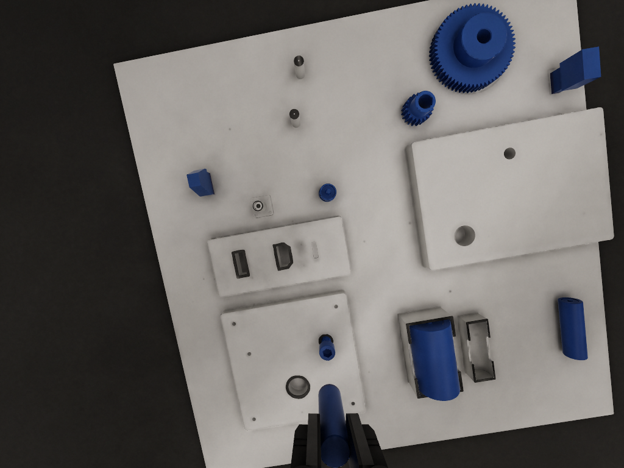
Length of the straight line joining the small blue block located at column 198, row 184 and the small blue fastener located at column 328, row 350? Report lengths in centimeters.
around 16.7 centimeters

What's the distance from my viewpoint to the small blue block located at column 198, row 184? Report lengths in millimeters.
around 187 millimeters

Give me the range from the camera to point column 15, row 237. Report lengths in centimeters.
around 22.6 centimeters

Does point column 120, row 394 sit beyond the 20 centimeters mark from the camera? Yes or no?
yes

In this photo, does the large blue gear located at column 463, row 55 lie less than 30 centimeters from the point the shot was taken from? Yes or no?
yes

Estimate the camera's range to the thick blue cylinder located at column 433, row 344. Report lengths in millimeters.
around 188 millimeters

